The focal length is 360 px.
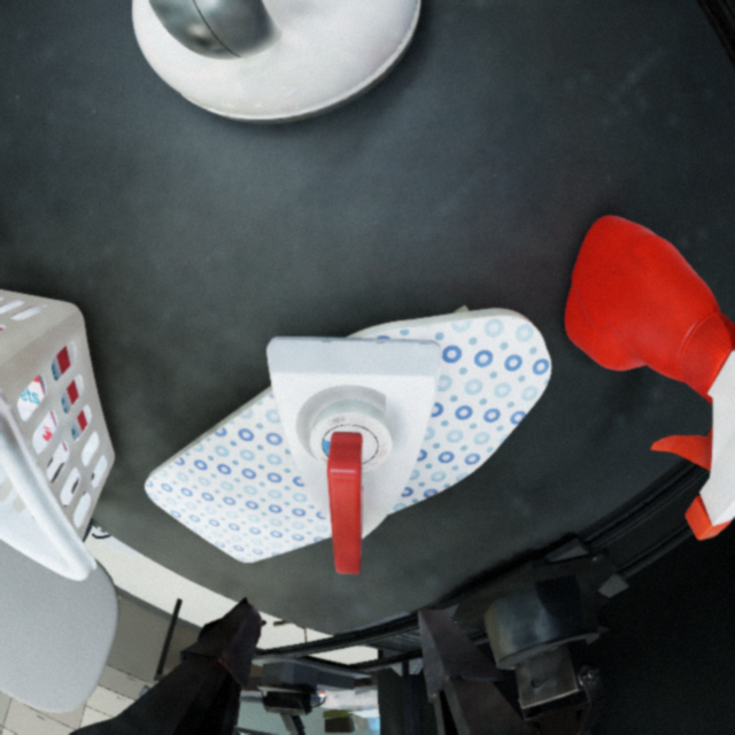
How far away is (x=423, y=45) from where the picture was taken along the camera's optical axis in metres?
0.12

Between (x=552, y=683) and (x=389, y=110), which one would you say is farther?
(x=552, y=683)

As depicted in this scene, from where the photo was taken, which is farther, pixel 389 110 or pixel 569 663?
pixel 569 663

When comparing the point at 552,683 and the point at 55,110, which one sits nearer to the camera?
the point at 55,110

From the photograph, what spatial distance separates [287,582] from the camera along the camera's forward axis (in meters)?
0.36

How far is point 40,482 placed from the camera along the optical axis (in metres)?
0.12

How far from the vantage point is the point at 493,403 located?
0.18 metres

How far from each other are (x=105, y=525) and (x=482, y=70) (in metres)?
0.53

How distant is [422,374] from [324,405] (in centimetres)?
4.2

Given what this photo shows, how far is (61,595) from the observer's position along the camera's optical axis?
0.54m

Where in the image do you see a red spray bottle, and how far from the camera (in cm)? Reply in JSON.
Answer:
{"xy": [635, 310], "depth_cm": 12.2}

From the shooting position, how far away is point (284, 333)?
7.75 inches

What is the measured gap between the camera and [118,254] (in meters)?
0.17

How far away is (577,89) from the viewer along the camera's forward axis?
123 mm

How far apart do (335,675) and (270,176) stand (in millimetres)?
837

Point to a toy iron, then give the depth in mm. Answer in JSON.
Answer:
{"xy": [371, 394], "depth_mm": 146}

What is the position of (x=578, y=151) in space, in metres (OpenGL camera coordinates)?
(0.108, 0.111, -0.140)

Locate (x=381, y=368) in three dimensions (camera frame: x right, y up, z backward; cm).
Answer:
(0.6, 0.0, -14.5)

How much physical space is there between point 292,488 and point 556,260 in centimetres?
20.4

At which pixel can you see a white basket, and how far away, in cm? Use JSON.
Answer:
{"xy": [61, 549], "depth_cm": 14.1}
